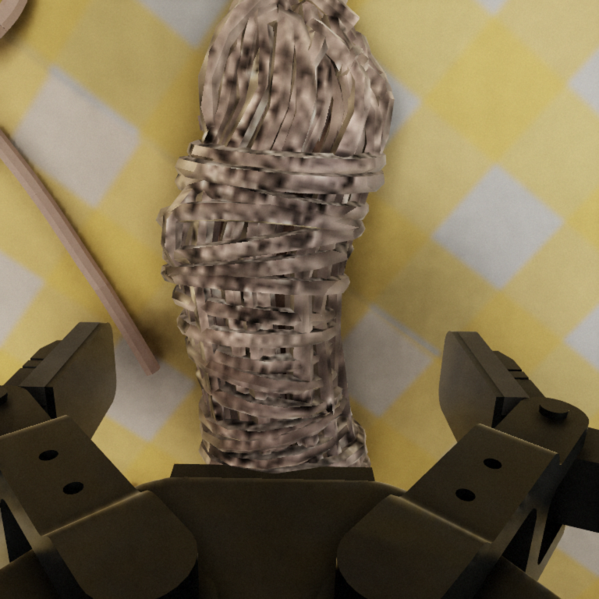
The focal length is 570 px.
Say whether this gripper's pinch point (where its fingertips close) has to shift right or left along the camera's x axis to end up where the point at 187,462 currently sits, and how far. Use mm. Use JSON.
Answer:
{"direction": "left", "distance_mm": 33}

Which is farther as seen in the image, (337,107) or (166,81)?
(166,81)

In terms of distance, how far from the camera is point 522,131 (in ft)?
0.53

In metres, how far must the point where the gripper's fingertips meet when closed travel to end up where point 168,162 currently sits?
0.06

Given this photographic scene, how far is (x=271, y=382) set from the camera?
144 millimetres

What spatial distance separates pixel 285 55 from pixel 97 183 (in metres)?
0.07

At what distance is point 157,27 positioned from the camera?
0.490 feet

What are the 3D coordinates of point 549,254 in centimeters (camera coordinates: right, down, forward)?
(7.6, -1.4, 17.3)

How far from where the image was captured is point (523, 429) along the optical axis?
0.10 meters

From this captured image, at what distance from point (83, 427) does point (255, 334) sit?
44 millimetres

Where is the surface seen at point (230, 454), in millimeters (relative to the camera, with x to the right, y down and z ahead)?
(-19, 42, 154)

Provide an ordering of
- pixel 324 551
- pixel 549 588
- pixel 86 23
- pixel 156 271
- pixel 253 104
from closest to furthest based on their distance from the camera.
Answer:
pixel 324 551, pixel 253 104, pixel 86 23, pixel 156 271, pixel 549 588

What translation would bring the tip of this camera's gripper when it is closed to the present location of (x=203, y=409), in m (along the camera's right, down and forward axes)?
(-0.021, 0.017, 0.004)

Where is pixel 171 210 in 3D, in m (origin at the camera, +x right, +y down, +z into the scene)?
(-0.030, -0.021, 0.135)

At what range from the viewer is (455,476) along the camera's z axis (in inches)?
3.02

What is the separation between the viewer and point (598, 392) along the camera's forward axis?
0.619 ft

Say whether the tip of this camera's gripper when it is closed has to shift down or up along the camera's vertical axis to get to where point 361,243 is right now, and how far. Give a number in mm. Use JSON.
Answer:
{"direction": "up", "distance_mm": 31}

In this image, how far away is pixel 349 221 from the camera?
0.14 metres

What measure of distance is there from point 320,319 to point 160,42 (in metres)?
0.09

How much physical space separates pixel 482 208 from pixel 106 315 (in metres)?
0.12

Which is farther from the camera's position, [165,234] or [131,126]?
[131,126]

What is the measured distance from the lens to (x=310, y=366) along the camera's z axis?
14.7cm

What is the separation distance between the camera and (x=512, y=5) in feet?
0.49

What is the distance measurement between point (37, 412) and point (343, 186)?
7.8 centimetres

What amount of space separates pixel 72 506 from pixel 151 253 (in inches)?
4.29

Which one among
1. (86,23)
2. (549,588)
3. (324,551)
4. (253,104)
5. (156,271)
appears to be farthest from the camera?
(549,588)

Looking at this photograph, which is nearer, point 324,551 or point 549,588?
point 324,551
